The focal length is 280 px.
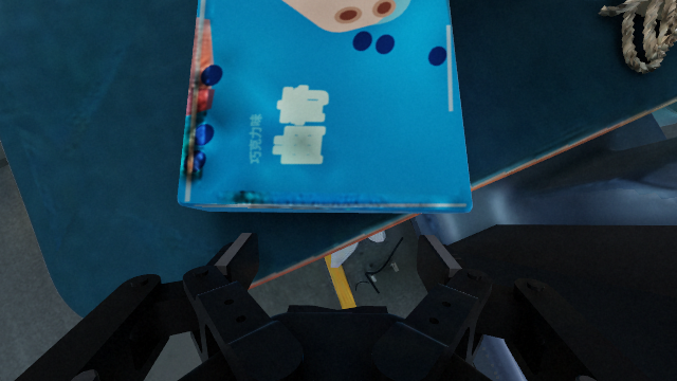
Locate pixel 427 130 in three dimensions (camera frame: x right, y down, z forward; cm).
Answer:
(4.7, -3.2, 14.7)

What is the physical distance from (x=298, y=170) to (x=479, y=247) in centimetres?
48.7

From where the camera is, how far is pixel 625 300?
0.800 ft

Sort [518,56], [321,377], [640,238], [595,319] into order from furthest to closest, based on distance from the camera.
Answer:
1. [640,238]
2. [595,319]
3. [518,56]
4. [321,377]

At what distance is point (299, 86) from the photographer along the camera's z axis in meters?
0.147

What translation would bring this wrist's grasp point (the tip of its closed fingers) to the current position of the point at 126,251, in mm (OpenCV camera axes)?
(-140, 10, 30)

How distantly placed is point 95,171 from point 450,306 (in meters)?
0.230

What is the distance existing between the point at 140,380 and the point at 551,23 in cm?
32.0

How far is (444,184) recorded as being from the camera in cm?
14.3

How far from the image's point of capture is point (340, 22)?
152 millimetres

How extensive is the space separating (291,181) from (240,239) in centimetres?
3.7

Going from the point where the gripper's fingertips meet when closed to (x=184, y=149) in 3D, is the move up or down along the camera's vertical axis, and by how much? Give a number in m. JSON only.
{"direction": "up", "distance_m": 0.051}

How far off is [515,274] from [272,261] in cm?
36.4

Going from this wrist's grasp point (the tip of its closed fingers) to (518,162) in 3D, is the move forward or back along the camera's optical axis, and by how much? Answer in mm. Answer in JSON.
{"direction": "forward", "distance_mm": 47}

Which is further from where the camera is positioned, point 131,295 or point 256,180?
point 256,180

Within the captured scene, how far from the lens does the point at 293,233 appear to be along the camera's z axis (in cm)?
18.9

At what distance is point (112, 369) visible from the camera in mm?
73

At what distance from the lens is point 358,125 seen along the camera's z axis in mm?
145

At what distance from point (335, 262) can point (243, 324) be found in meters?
0.862

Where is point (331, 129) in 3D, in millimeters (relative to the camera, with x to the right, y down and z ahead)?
(-4, -32, 145)

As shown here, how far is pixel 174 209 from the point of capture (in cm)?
18.8

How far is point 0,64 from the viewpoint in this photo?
196 millimetres

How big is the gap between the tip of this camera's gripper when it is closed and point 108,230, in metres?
0.156

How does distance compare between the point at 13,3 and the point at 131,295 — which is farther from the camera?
the point at 13,3

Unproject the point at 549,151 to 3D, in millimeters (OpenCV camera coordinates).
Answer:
(154, -28, 203)

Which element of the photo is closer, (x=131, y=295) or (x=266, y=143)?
(x=131, y=295)

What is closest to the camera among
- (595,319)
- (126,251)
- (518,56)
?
(126,251)
